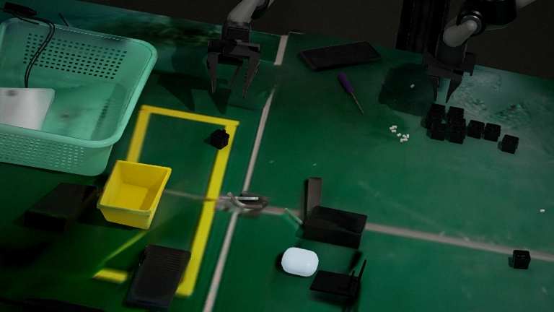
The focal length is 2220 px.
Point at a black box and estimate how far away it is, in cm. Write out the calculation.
Pixel: (62, 214)
Endpoints: (49, 192), (73, 222)
Span in pixels = sqrt((73 - 49)^2 + (222 - 192)^2) = 38 px
True span ≈ 7.4 cm
Distance from the camera = focal length * true span / span in pixels = 2220 * 7.4 / 38 = 432.3 cm
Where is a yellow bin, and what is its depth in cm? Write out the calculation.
Pixel: (138, 194)
Endpoints: (106, 181), (158, 202)
Span in pixels = sqrt((158 - 106)^2 + (202 - 181)^2) = 56 px
True span ≈ 10.8 cm
Distance from the camera = focal length * true span / span in pixels = 2220 * 10.8 / 56 = 428.1 cm
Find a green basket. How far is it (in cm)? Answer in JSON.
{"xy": [95, 101], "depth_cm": 434.3}
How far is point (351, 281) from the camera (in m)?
3.933
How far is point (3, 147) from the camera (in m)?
4.125
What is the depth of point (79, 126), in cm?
426.7
